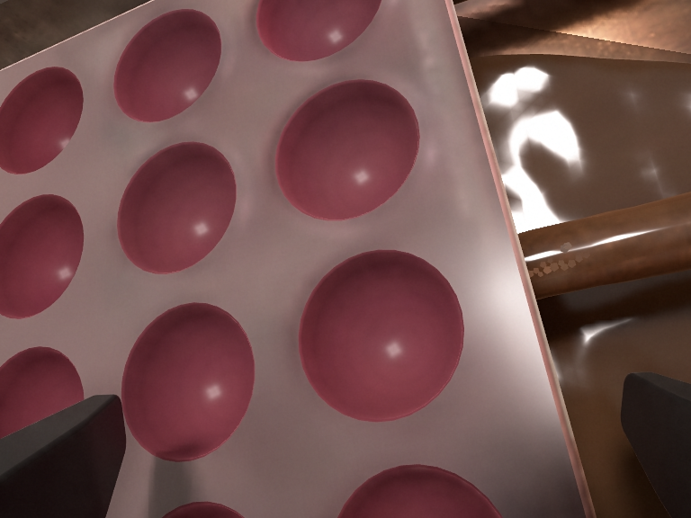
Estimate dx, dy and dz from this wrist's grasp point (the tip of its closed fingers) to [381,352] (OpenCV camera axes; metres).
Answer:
(0.002, -0.008, 0.019)

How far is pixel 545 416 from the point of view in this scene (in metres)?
0.096

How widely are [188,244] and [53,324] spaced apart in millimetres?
35

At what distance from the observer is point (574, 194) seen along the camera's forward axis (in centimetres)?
16.5

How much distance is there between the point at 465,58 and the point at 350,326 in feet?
0.190

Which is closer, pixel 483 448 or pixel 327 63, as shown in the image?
pixel 483 448

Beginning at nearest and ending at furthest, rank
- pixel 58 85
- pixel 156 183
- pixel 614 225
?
1. pixel 614 225
2. pixel 156 183
3. pixel 58 85

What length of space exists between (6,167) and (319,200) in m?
0.088

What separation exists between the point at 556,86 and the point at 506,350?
3.92 inches

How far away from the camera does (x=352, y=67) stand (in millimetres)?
128

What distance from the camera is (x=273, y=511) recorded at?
107 mm

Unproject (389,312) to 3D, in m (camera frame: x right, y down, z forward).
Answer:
(0.009, 0.011, 0.126)

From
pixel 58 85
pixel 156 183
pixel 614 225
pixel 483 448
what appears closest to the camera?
pixel 483 448

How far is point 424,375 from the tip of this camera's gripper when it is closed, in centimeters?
1.7

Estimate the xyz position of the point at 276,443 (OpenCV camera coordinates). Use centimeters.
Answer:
(-1.2, 3.3, 11.1)

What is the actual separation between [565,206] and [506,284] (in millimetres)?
71

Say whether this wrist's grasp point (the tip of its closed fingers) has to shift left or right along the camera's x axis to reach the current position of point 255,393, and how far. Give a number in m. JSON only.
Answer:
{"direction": "left", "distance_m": 0.022}

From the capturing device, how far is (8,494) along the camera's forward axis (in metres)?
0.071

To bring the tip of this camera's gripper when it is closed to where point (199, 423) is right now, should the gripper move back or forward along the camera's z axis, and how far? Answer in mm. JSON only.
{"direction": "forward", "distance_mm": 26}

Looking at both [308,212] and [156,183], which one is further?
[156,183]

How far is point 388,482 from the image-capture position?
108 millimetres

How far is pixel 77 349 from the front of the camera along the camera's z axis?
133 mm

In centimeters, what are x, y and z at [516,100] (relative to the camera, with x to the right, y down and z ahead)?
(4.8, -4.5, 17.4)

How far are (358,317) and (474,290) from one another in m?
0.029

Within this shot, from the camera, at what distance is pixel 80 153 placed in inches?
5.92

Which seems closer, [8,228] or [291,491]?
[291,491]

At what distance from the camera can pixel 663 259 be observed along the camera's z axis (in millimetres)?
123
